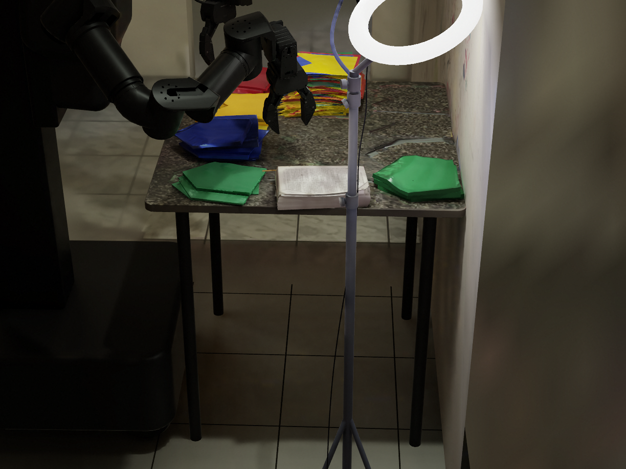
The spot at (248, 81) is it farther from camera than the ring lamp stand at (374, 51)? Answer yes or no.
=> Yes
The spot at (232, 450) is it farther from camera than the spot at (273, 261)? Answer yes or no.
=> No
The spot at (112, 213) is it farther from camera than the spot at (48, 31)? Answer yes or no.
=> Yes
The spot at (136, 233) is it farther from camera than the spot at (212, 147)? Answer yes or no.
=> Yes
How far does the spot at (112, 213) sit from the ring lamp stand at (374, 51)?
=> It comes to 2.06m.
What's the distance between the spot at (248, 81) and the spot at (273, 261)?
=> That's roughly 0.88m.
